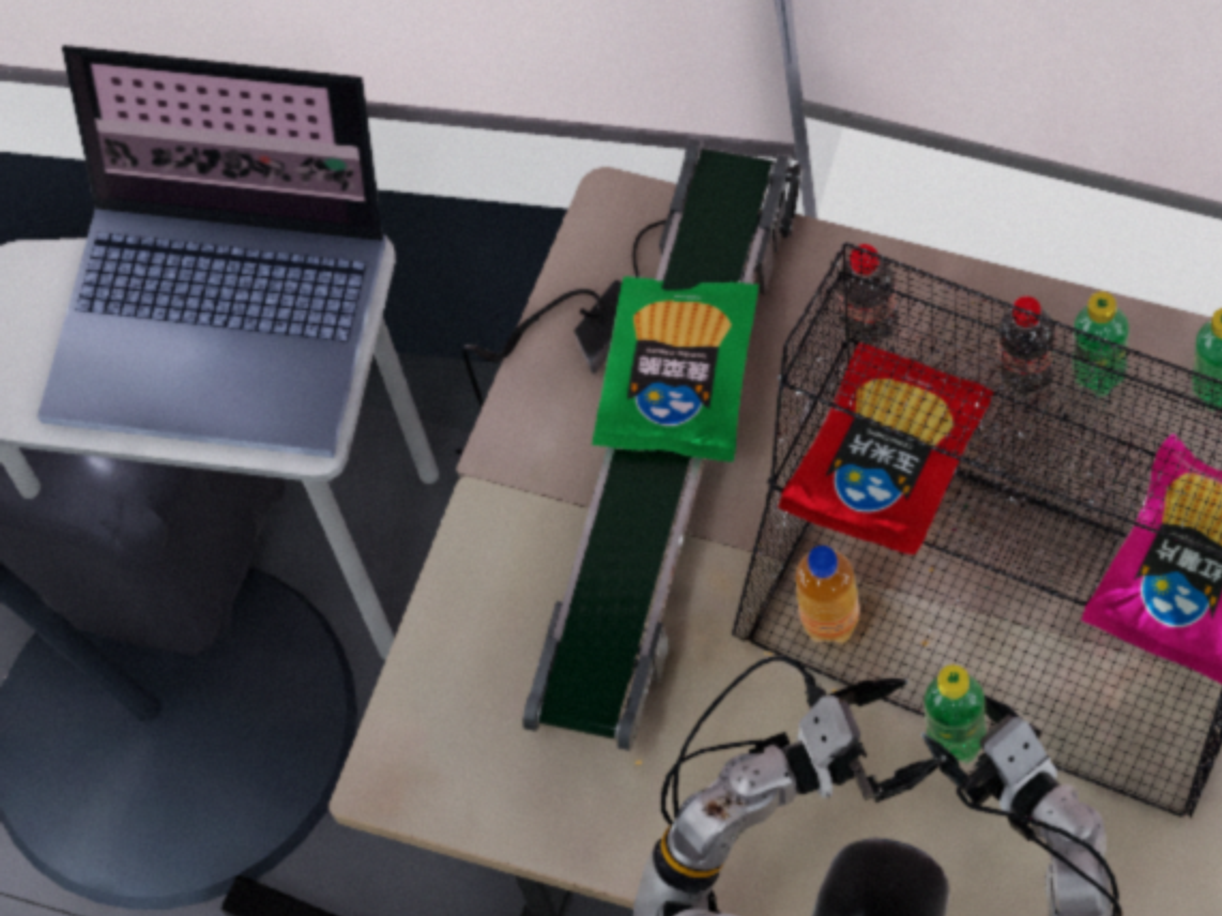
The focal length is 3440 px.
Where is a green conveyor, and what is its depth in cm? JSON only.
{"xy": [630, 555], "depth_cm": 355.8}
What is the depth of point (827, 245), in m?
3.78
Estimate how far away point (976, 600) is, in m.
3.60
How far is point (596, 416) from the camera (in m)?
3.71
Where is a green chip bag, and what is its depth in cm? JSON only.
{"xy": [698, 382], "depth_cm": 361.1}
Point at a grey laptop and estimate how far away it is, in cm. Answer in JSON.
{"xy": [230, 296], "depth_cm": 398.8}
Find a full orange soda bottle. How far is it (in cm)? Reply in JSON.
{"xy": [837, 613], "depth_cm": 350.2}
